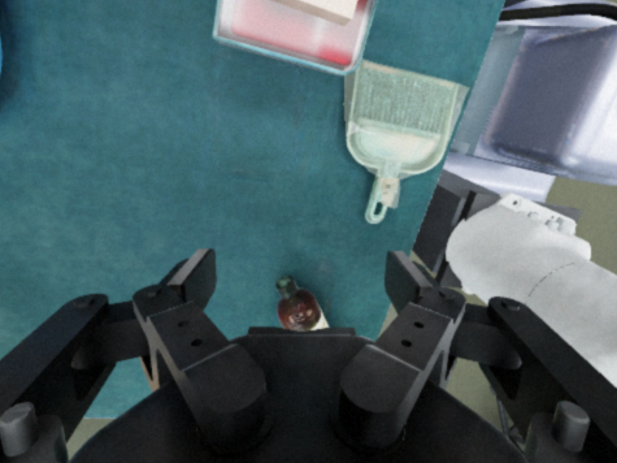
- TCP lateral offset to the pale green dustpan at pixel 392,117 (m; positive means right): 0.118
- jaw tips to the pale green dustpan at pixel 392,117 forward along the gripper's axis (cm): 24.1
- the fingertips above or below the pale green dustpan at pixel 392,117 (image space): below
